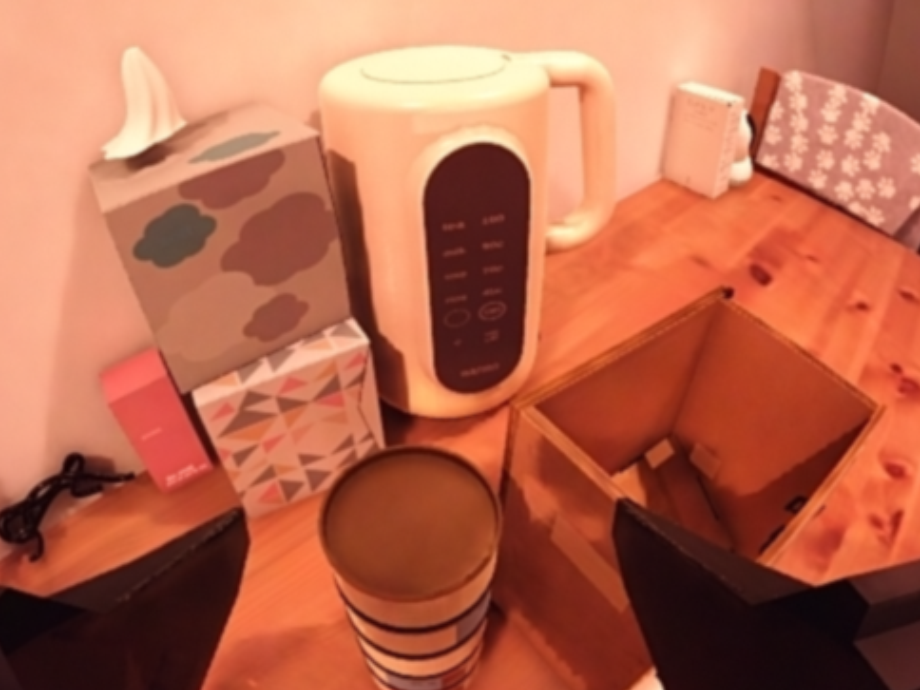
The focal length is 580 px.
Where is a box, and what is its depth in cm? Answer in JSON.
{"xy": [143, 388], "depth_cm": 36.0}
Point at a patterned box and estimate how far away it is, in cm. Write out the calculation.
Pixel: (259, 421)
Edge pixels: (219, 457), (376, 385)
Apparent span = sqrt((376 - 219)^2 + (457 - 385)^2) = 173 px
Actual span: about 11.0 cm
Distance = focal length * actual span / apparent span = 580 * 11.0 / 173 = 36.9 cm
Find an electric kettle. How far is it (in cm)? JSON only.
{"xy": [413, 122], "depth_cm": 28.2}
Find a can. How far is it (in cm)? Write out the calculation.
Pixel: (409, 529)
Edge pixels: (319, 536), (499, 536)
Apparent span = 499 - 319 = 180 px
Actual span: about 6.5 cm
Distance = focal length * actual span / apparent span = 580 * 6.5 / 180 = 20.9 cm
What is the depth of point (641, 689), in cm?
28.7
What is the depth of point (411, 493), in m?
0.217
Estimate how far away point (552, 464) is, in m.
0.218
